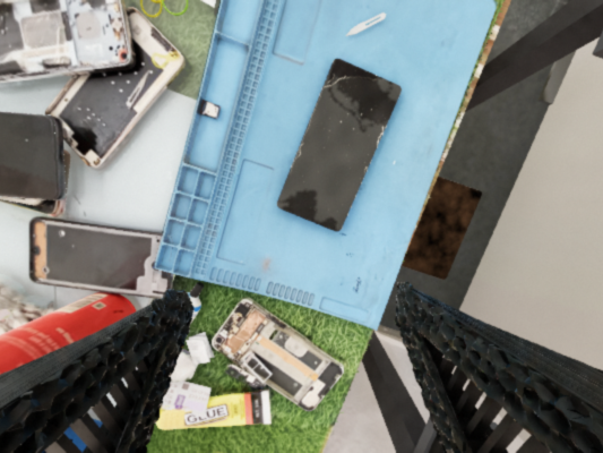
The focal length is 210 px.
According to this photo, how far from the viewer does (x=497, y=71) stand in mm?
370

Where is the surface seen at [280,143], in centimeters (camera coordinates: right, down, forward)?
(-2.2, -8.7, 22.5)

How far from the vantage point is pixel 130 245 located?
9.04 inches

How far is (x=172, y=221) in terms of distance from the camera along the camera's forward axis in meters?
0.227

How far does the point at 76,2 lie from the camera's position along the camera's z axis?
0.200 meters

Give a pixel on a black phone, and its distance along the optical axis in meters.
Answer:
(322, 177), 0.222 meters

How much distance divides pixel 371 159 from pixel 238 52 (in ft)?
0.551

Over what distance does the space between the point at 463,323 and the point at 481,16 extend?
310 millimetres

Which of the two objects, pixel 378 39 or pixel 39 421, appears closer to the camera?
pixel 39 421

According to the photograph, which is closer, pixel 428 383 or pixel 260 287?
pixel 428 383

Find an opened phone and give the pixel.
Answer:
(277, 343)

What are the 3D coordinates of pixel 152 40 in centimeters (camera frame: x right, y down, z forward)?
(-14.5, -18.1, 20.9)

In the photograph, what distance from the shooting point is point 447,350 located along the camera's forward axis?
0.065 m

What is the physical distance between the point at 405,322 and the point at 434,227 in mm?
739

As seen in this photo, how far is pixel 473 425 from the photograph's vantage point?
6.1 cm

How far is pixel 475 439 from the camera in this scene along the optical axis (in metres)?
0.063

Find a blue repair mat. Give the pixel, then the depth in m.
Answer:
(252,154), 0.225 m

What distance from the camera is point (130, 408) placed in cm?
6.7

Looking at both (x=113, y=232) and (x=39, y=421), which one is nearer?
(x=39, y=421)

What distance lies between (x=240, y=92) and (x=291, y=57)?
0.063 metres
